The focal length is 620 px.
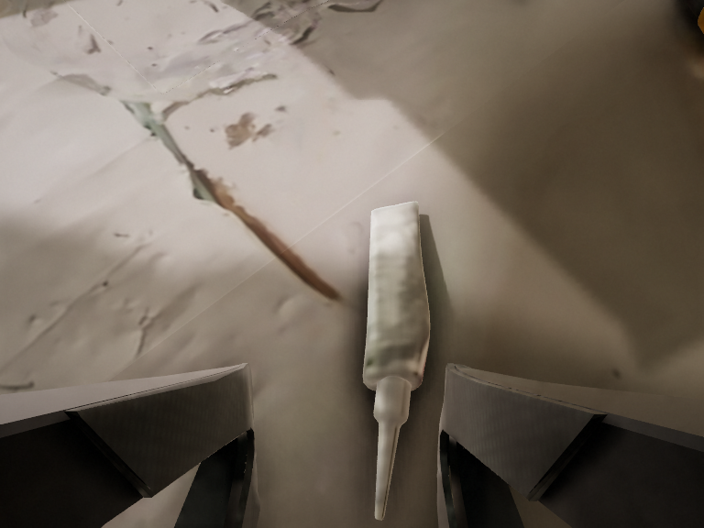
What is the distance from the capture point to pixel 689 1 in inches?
7.54

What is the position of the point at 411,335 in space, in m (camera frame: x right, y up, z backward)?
(0.013, -0.015, -0.132)

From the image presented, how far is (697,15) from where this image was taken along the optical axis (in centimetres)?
18.9

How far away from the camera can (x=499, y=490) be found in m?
0.09

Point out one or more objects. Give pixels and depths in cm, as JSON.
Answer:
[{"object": "whitish glue tube", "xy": [390, 333], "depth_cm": 13.3}]

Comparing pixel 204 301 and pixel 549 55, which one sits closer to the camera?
pixel 204 301

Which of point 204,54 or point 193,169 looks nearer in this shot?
point 193,169

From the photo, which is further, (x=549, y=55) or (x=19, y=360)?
(x=549, y=55)

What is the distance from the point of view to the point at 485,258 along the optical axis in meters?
0.15

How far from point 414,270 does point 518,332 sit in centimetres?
2.8

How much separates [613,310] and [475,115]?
67 millimetres

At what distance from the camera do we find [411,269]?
0.14 metres

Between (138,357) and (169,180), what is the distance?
5.1 cm

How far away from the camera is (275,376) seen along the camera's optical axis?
0.459 ft

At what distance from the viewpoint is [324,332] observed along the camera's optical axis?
0.14m

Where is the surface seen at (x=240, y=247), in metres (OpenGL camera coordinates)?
(-0.028, 0.004, -0.157)

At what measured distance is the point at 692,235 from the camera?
6.12 inches

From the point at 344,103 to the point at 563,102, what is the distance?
63 mm
